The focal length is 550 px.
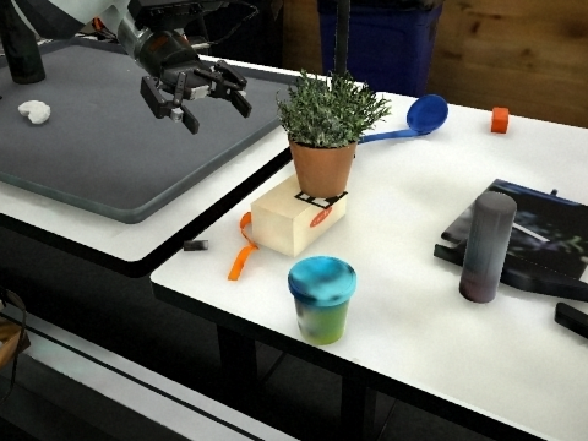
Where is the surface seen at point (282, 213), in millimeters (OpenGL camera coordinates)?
(-15, 9, -703)

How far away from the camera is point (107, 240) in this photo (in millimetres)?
753

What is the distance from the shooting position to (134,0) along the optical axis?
28.50 inches

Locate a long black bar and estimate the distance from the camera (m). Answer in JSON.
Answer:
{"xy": [520, 276], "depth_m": 0.652}

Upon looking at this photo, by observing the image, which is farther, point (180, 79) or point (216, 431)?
point (180, 79)

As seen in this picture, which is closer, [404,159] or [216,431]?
[216,431]

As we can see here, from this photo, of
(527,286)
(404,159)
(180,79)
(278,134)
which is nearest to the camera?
(527,286)

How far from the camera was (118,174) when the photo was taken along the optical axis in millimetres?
905

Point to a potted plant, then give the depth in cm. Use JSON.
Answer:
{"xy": [321, 159], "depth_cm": 68.7}

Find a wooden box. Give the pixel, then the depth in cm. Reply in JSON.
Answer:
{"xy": [289, 211], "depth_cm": 70.8}

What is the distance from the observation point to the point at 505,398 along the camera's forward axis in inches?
20.89

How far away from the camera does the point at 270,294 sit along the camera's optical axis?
2.189 ft

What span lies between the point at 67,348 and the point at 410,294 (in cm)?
50.3

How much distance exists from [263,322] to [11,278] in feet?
5.145

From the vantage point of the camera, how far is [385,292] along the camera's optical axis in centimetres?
66.6

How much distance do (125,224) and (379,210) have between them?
1.210ft

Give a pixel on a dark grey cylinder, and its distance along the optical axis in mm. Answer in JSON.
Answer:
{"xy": [499, 218], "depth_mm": 577}

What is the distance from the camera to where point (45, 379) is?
0.766 meters

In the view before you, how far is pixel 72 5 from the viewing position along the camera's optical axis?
746mm

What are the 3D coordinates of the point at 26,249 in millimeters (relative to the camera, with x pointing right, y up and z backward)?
(-975, -105, -2034)

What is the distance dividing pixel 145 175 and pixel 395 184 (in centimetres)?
40.6
